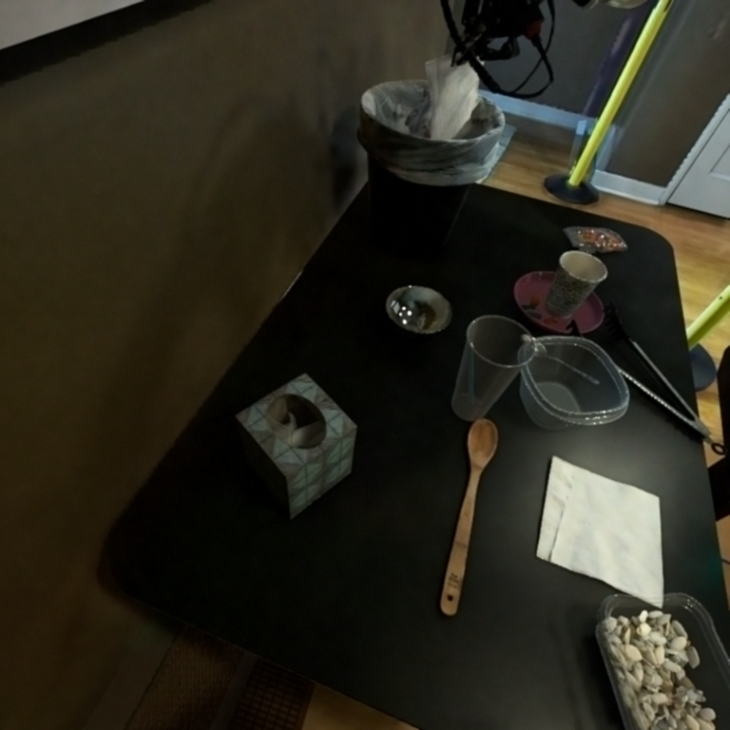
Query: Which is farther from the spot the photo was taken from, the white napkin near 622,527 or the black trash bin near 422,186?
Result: The black trash bin.
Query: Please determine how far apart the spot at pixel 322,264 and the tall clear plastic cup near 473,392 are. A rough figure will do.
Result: 0.47m.
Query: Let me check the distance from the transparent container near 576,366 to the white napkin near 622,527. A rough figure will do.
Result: 0.27m.
